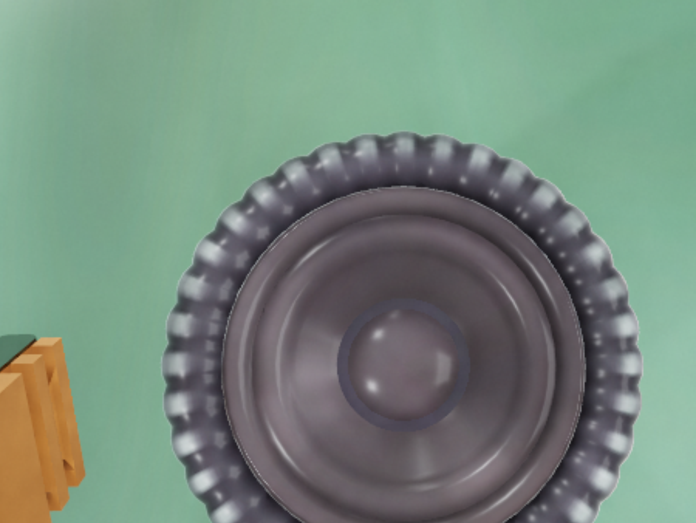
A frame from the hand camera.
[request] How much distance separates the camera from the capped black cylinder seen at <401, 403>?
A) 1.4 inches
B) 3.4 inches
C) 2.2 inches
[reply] B
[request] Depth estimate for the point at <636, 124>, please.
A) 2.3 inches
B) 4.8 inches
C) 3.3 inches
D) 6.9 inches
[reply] D
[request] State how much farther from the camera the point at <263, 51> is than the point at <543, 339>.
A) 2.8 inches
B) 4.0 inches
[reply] B
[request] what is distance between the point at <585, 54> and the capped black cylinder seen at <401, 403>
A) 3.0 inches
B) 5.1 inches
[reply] B
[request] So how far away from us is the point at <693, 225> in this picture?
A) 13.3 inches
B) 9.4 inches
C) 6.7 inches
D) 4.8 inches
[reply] C
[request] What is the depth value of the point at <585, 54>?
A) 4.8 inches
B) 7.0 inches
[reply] B
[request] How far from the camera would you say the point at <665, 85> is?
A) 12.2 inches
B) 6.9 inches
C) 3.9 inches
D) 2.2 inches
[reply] B
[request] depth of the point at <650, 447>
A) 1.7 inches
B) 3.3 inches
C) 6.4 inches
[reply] C
